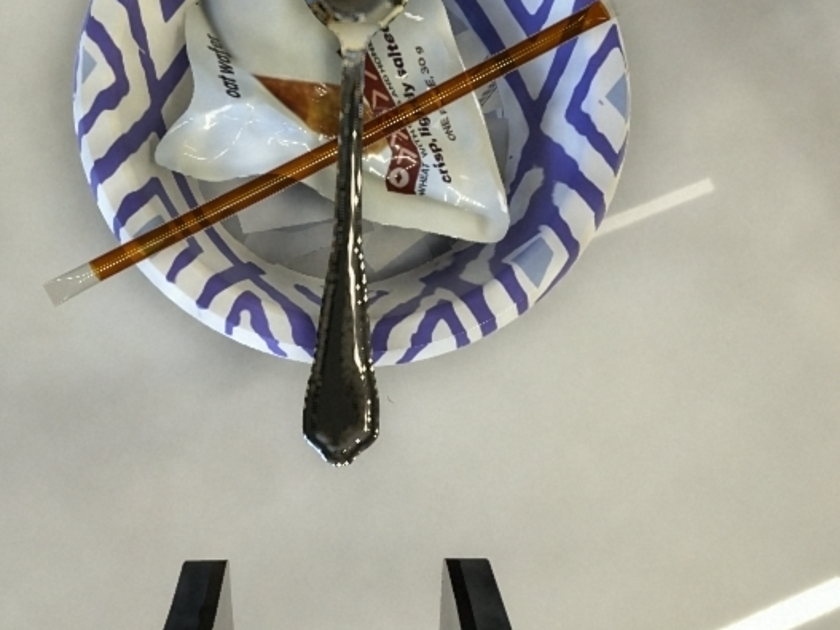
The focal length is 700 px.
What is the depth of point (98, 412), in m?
0.21
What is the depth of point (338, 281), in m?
0.17
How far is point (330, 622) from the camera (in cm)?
20.8
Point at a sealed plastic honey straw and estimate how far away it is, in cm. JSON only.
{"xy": [117, 260], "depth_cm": 17.4}
